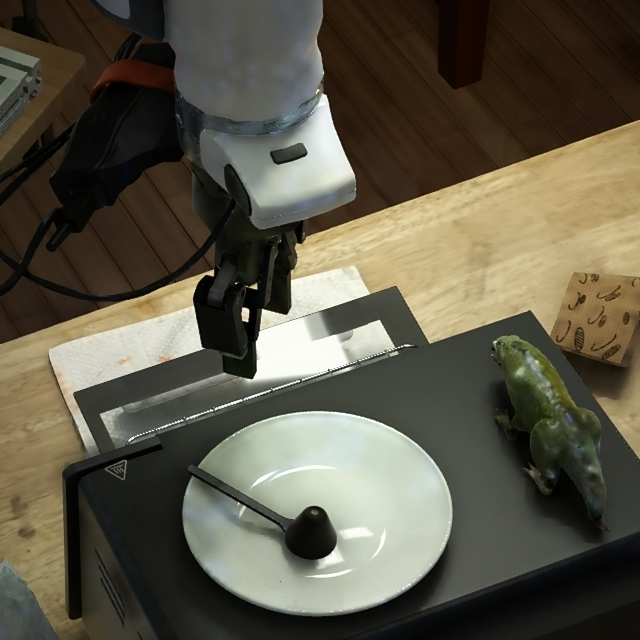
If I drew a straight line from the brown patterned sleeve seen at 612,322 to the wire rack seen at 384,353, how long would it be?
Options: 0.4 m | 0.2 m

0.2 m

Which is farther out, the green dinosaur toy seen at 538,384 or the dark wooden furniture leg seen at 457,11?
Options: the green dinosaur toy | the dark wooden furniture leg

the dark wooden furniture leg

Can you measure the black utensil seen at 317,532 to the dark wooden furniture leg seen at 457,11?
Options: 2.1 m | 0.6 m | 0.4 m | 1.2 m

2.1 m

